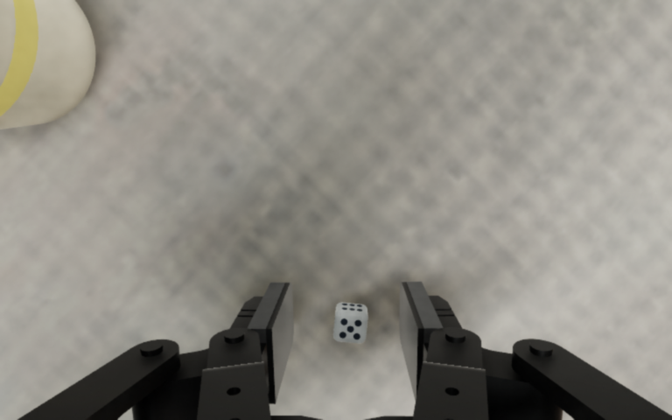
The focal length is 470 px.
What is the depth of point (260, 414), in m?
0.08
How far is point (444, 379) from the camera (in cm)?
8.7
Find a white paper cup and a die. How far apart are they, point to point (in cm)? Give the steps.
White paper cup: pixel (71, 37), depth ≈ 13.8 cm
Die: pixel (351, 329), depth ≈ 15.6 cm
Offset in the image plane ≈ 12.4 cm
Depth offset = 15.6 - 13.8 = 1.8 cm
Distance = sqrt(offset in the image plane^2 + depth offset^2) = sqrt(12.4^2 + 1.8^2) = 12.5 cm
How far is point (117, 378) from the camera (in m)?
0.10
